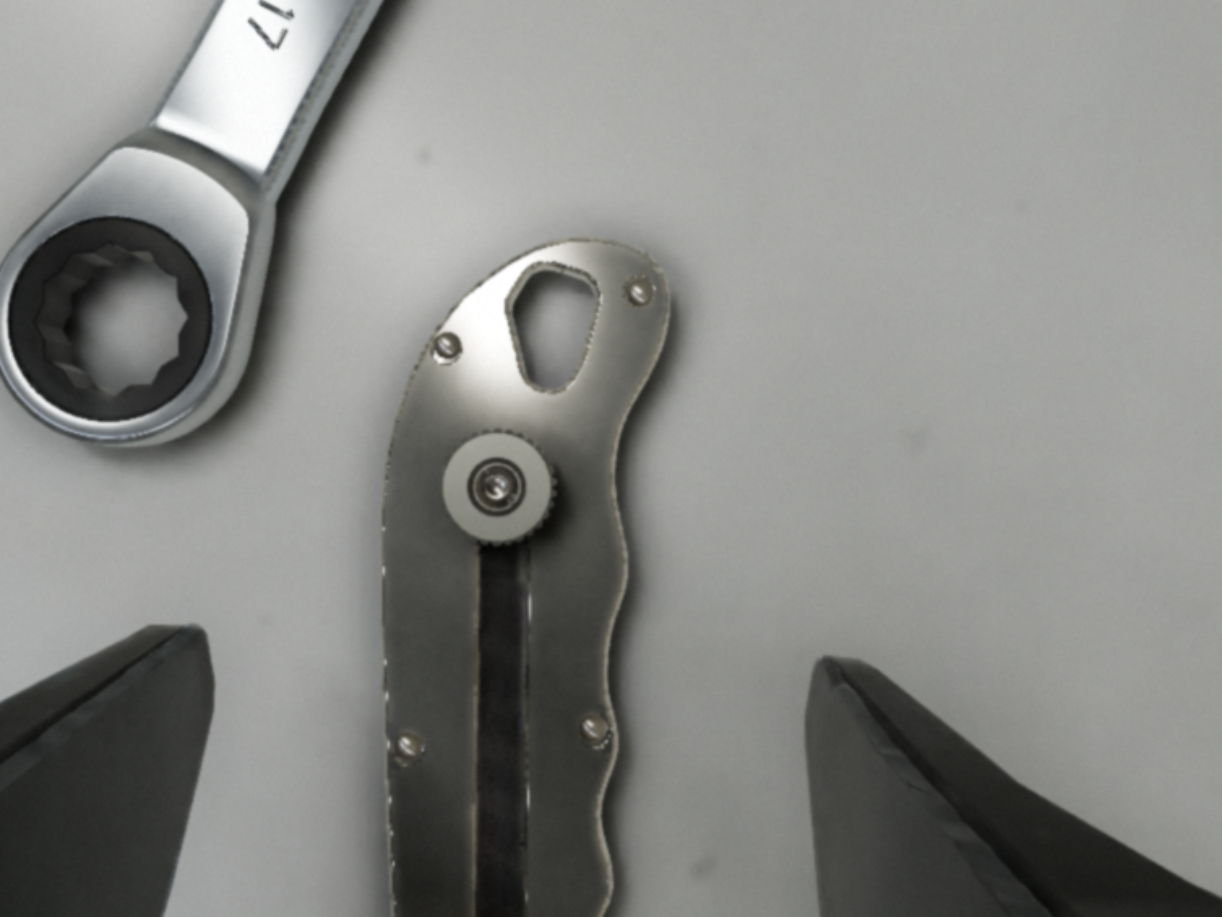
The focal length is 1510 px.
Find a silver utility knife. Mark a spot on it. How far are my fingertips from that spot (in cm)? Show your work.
Where the fingertips would meet: pixel (509, 621), depth ≈ 14.4 cm
Silver utility knife: pixel (490, 713), depth ≈ 19.5 cm
Ahead = object depth − fingertip depth = 19.5 − 14.4 = 5.1 cm
Right of the fingertips ≈ -0.4 cm
Down from the fingertips ≈ 1.9 cm
Distance = √(ahead² + right² + down²) = √(5.1² + (-0.4)² + 1.9²) = 5.5 cm
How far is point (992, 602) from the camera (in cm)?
20.1
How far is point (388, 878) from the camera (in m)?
0.201
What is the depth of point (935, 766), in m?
0.111
